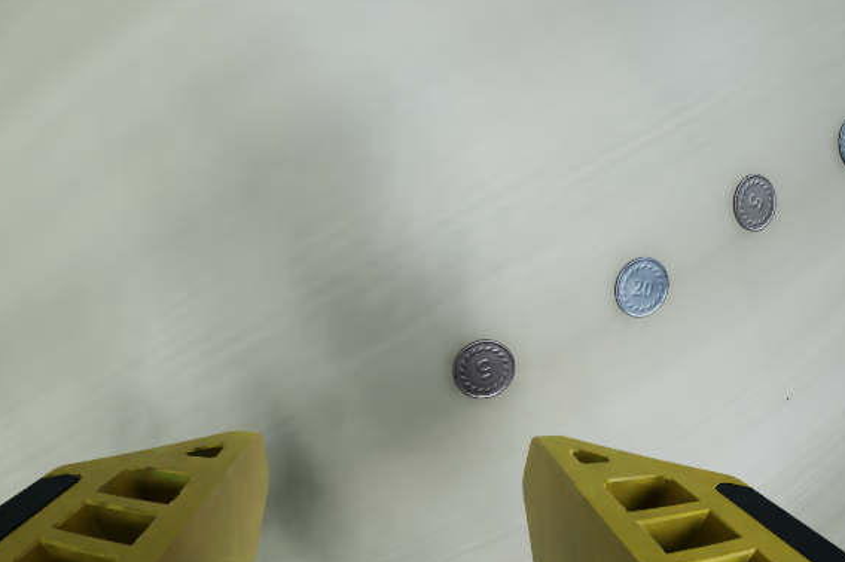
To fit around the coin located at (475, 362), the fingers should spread 2.4 centimeters.
